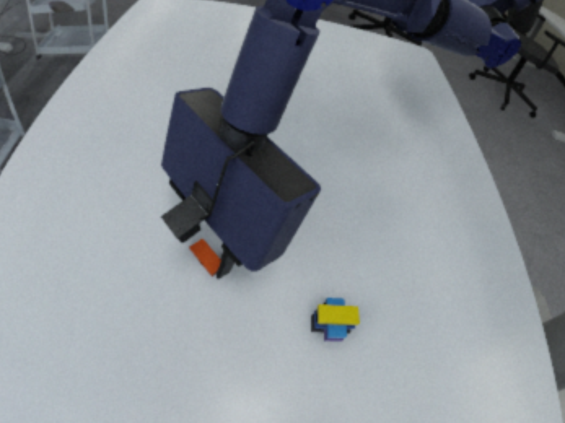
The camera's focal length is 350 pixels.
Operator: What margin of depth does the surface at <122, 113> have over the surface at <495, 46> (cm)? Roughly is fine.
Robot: 15 cm
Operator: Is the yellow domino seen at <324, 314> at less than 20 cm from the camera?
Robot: No
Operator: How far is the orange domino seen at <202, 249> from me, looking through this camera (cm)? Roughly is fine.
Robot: 39 cm
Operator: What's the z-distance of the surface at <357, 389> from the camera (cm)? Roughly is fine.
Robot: 33 cm
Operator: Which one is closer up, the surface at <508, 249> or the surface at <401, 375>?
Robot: The surface at <401, 375>
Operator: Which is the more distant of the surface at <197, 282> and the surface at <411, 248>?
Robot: The surface at <411, 248>
